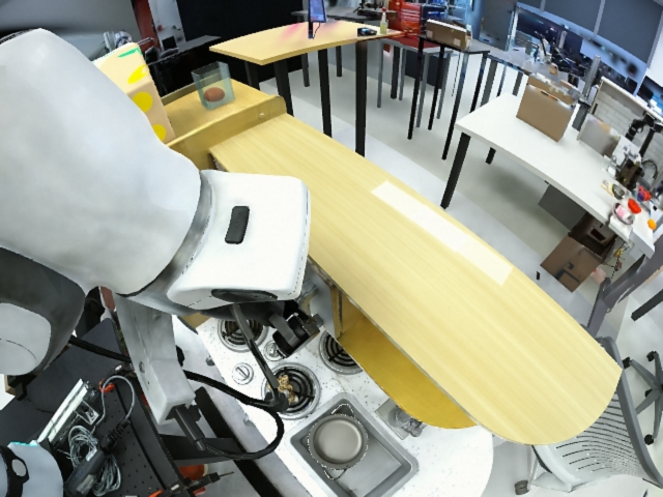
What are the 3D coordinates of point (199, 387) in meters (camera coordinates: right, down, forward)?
(-0.592, 0.624, 1.087)

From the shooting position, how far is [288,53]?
946mm

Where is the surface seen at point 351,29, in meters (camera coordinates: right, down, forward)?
(0.108, -1.168, 1.217)

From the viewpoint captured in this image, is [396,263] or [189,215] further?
[396,263]

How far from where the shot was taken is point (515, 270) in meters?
0.26

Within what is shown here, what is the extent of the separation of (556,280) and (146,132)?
1860 mm

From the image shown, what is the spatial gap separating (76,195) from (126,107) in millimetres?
43

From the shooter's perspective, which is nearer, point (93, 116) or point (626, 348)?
point (93, 116)

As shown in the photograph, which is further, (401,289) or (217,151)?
(217,151)

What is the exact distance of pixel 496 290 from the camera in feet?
0.81

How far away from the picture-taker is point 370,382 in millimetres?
585

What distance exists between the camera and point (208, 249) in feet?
0.43

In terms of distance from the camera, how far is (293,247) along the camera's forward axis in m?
0.13

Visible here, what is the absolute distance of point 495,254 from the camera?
10.70 inches

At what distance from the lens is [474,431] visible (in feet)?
1.61

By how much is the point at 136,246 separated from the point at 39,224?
4.5cm

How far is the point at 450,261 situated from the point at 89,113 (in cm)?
29.3
